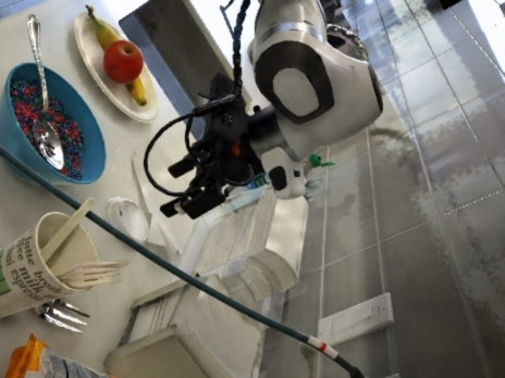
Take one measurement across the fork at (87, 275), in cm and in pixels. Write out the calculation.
Real size ≈ 2.4 cm
Edge pixels: (86, 263), (88, 286)
Size in the image = √((88 − 86)² + (286 − 263)²) = 23 px
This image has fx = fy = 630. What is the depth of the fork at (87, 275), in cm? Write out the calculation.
Depth = focal length × real size ÷ size in the image = 630 × 2.4 ÷ 23 = 65.7 cm
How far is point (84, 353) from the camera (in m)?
0.766
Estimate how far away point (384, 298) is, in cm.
87.7
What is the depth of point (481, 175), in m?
1.016
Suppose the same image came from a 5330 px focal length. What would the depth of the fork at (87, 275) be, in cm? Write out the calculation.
Depth = focal length × real size ÷ size in the image = 5330 × 2.4 ÷ 23 = 556.2 cm
